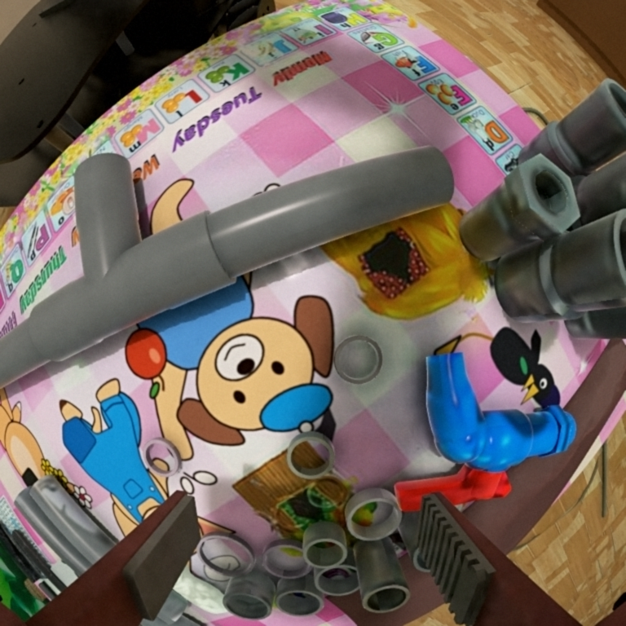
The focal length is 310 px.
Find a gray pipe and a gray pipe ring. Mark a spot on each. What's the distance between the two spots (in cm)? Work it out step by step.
Gray pipe: pixel (372, 189), depth ≈ 12.3 cm
Gray pipe ring: pixel (304, 436), depth ≈ 14.2 cm
Offset across the image ≈ 11.8 cm
Depth offset = 14.2 − 12.3 = 1.9 cm
Distance = √(offset across the image² + depth offset²) = √(11.8² + 1.9²) = 12.0 cm
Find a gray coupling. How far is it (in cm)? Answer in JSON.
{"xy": [516, 204], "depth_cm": 9.9}
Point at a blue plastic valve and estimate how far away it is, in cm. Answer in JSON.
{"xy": [450, 405], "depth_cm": 12.4}
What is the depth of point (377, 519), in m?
0.146
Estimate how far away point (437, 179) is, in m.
0.125
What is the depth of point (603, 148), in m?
0.092
